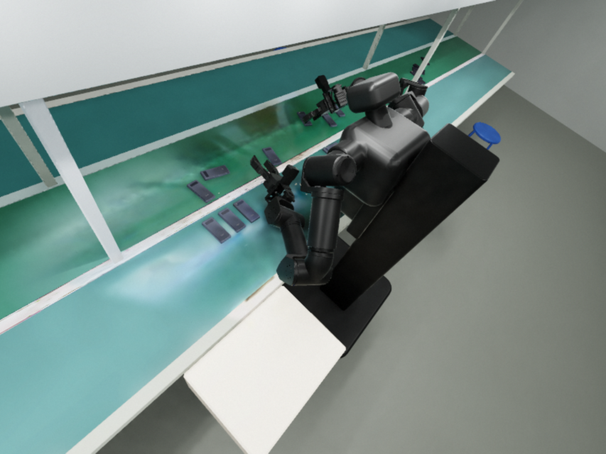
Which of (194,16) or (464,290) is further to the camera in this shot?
(464,290)

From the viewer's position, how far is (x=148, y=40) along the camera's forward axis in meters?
0.474

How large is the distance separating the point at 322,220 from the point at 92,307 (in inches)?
28.11

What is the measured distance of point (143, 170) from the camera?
1199mm

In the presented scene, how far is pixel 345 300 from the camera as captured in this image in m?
1.448

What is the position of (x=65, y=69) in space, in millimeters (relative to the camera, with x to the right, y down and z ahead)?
(-325, -217, 425)

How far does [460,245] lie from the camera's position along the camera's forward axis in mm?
2459

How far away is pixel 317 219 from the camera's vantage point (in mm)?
791

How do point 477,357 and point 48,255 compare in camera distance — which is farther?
point 477,357

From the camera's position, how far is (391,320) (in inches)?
75.03

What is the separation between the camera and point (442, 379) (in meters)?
1.766

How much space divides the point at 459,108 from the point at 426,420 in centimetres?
219.5

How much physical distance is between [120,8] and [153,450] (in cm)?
159.2

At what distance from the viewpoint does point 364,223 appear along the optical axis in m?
1.042

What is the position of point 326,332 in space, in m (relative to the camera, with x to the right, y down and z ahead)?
(0.089, 0.372, 1.028)

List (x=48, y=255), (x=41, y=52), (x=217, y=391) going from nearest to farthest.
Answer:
(x=41, y=52)
(x=217, y=391)
(x=48, y=255)

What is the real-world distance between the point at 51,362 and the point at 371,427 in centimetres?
144.5
